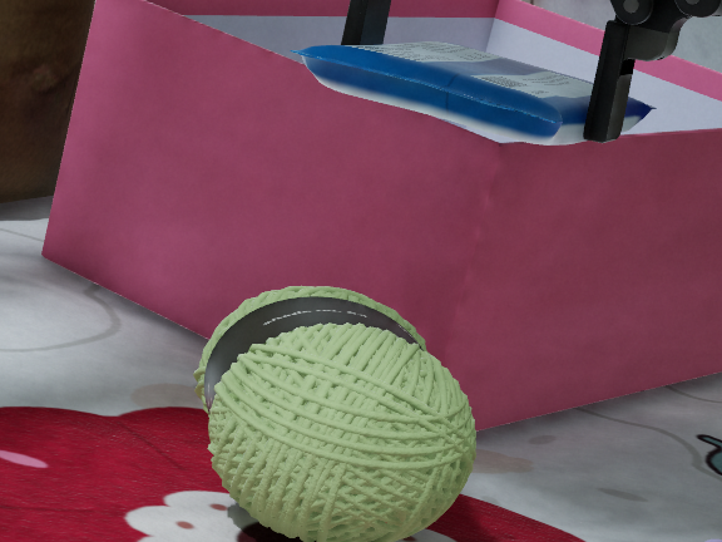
**Which sits in front relative to the camera, the spot at [36, 54] or the blue wet wipes pack @ [504, 85]?**
blue wet wipes pack @ [504, 85]

**With the spot at [114, 235] as zero, what's the depth of the spot at [718, 37]? (in mm)**
352

**Is the distance from the camera to the spot at [321, 452] smaller than the distance from the camera to the spot at [480, 16]?**
Yes.

**What's the depth of the green yarn ball @ [315, 374] in this frame? (in mm)**
690

**How much greater is the camera distance to the spot at [143, 183] than to the spot at [676, 19]? (in mm)**
190

**How distant is the green yarn ball @ [315, 374] from the blue wet wipes pack @ [504, 85]? (in mm)**
107

**How far does the spot at [143, 183] sit from the spot at [480, 16]? (in mm)**
277

